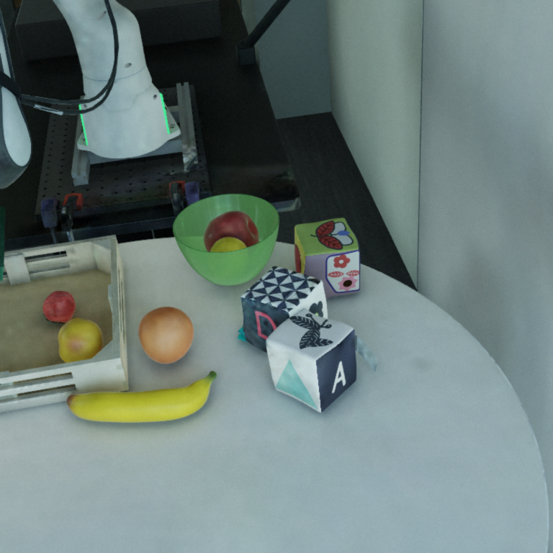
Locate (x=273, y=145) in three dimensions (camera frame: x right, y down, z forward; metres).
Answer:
(-0.006, -0.247, 1.620)

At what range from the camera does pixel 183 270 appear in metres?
1.289

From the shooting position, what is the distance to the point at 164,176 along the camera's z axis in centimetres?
152.9

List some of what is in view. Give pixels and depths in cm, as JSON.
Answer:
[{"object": "green bowl", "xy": [226, 267], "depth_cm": 118.7}, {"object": "red strawberry", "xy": [60, 300], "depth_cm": 117.2}, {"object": "patterned cube", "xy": [324, 345], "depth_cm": 100.3}, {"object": "yellow banana", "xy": [111, 412], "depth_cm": 102.1}, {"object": "orange fruit", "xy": [168, 335], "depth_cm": 108.1}]

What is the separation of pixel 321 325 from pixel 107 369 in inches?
10.68

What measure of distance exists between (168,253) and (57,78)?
32.31 inches

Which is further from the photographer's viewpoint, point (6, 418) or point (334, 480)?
point (6, 418)

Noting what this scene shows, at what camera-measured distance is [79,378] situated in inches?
41.87

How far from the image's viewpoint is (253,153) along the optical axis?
63.10 inches

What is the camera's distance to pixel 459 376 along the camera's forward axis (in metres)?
1.064

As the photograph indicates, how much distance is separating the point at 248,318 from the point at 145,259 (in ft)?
0.925

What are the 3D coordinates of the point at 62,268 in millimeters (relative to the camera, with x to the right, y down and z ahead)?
(-322, -11, 1289)

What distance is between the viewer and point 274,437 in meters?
1.007

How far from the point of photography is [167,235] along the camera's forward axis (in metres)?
2.672

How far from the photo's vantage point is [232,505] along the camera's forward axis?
0.933m

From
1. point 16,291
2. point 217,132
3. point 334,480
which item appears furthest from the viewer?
point 217,132

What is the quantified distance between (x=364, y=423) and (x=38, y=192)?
79.6 centimetres

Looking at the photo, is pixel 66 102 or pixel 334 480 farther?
pixel 66 102
